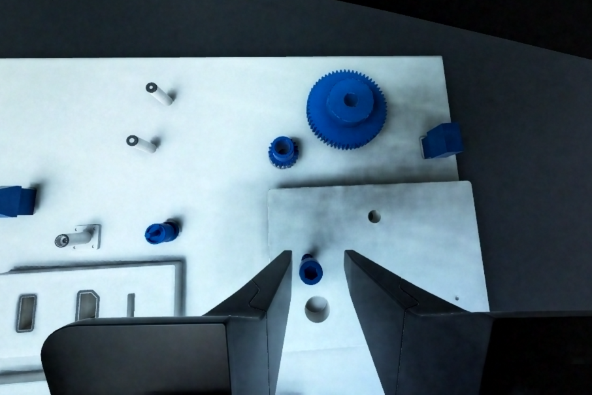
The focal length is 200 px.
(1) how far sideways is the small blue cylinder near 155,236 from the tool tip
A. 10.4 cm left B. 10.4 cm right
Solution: A.
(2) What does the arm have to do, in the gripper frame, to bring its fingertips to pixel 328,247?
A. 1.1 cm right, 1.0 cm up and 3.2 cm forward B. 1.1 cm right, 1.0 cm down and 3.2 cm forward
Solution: B.
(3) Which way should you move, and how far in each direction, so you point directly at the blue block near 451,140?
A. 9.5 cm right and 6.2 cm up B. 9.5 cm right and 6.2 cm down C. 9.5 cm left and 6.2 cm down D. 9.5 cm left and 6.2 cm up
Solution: A.
